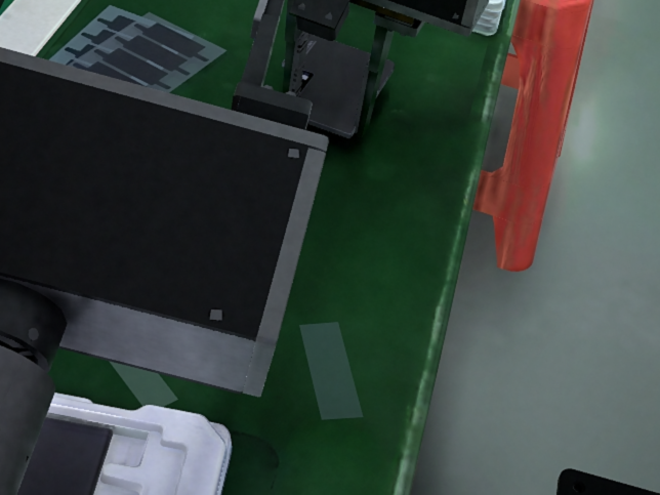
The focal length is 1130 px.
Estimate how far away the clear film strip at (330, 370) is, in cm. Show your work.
Actual size ≈ 2.1 cm
Endpoints: (311, 375), (349, 366)
Size in the image = sqrt((349 - 311)^2 + (375 - 366)^2) = 39 px
Depth = focal length * actual size / size in the image = 1130 * 2.1 / 39 = 60.8 cm
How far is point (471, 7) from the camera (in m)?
0.612
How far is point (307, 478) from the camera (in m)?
0.538
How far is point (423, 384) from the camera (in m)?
0.594
